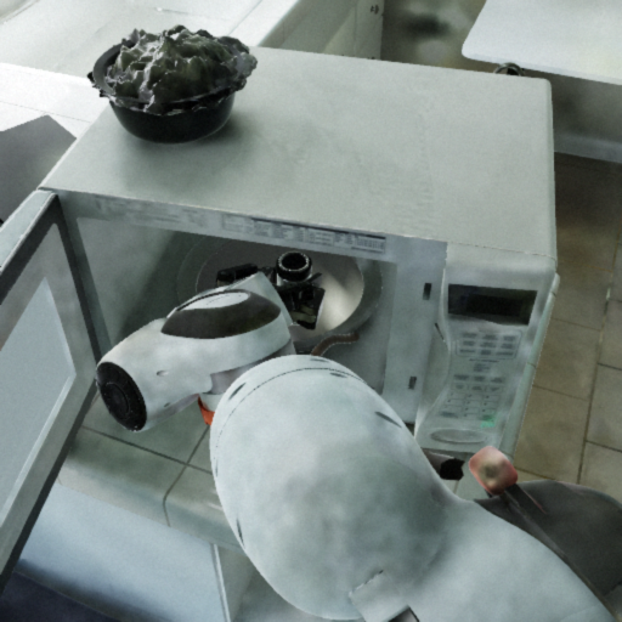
Of the two, the black bowl seen at (185,78) and the spot at pixel (154,265), the one nearest the camera is the black bowl seen at (185,78).
The camera is separated from the spot at pixel (492,412) by 0.83m.
The difference in camera distance, the spot at pixel (26,143) minus the spot at pixel (317,561), is 1.03m.
Of the two, the spot at pixel (332,57) and the spot at pixel (58,0), the one nearest the camera is the spot at pixel (332,57).
The distance from the camera to the spot at pixel (586,11) is 2.32m.
distance from the spot at pixel (154,265) to the spot at pixel (317,561) is roughly 0.78m
distance from the spot at pixel (26,143) to the spot at pixel (586,11) is roughly 1.81m
